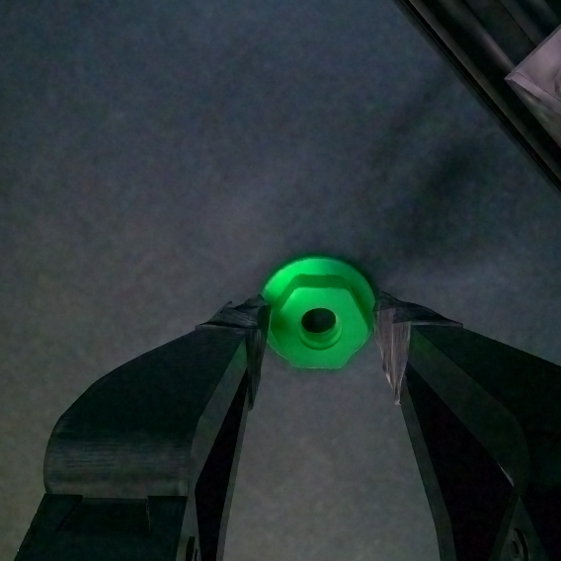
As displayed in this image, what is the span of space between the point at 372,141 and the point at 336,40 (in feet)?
0.09

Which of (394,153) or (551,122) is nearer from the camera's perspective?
(551,122)

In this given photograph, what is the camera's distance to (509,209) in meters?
0.15

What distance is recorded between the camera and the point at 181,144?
143mm

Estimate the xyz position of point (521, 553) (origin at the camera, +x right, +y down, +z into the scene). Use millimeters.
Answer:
(32, 36, 70)

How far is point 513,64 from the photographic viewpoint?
0.12m

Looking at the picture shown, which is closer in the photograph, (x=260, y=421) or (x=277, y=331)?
(x=277, y=331)

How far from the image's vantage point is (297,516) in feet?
0.61

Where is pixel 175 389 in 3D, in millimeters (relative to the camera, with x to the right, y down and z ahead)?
(-17, 17, 85)

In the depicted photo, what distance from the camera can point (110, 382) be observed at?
8.7cm

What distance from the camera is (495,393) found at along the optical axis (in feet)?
0.26

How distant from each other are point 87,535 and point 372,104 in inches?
4.61

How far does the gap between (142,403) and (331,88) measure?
96 mm

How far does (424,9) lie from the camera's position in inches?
4.58

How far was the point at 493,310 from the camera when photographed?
16.0 centimetres

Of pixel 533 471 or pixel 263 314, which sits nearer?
pixel 533 471

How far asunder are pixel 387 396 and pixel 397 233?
0.177ft
